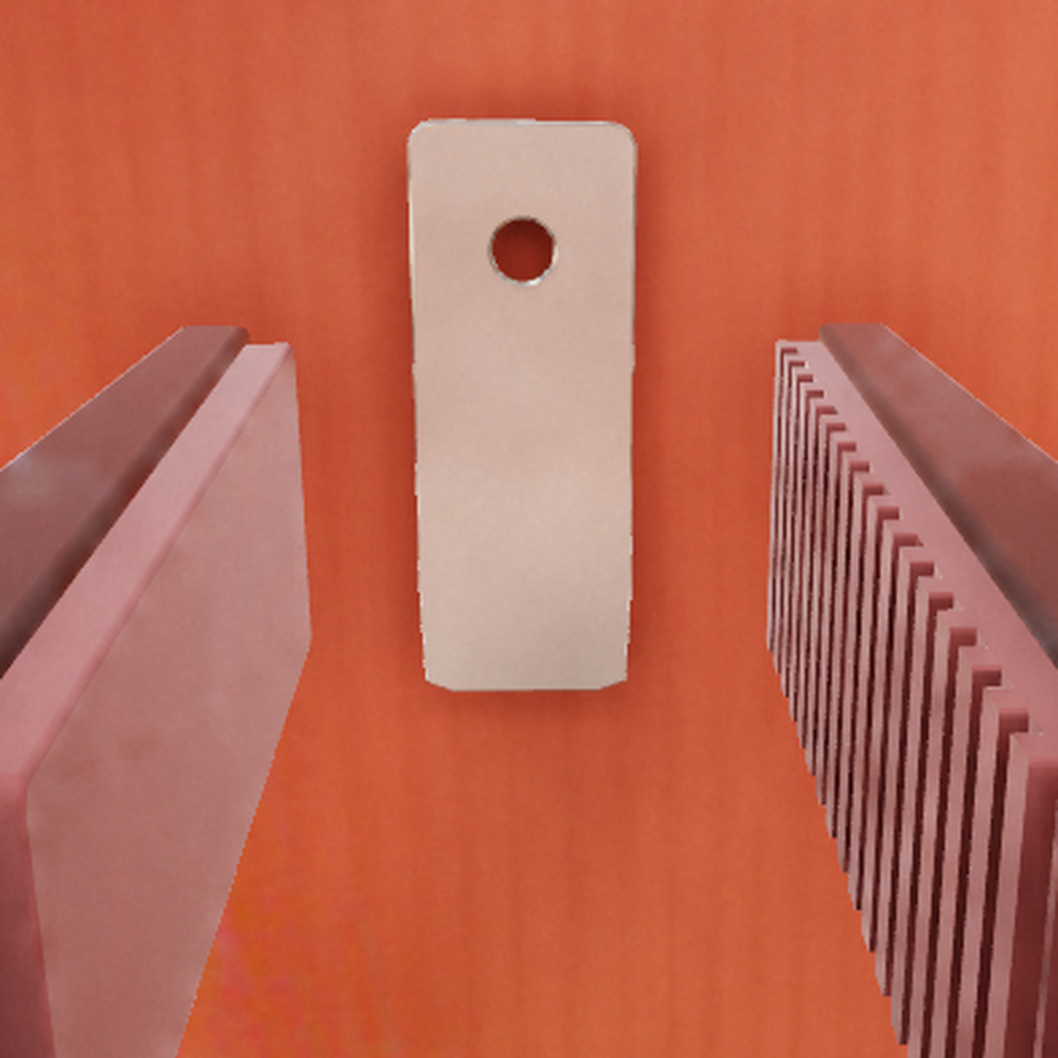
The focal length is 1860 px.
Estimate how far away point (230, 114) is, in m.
0.147
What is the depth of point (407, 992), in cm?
17.5
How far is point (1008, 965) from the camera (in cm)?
6.3
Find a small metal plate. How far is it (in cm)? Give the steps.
Location: (539, 580)
Opposite edges: (520, 121), (520, 691)
Apparent span = 691 - 121 = 570 px
Physical span ≈ 4.8 cm
Distance from the camera = focal length · physical span / apparent span = 1860 · 4.8 / 570 = 15.7 cm
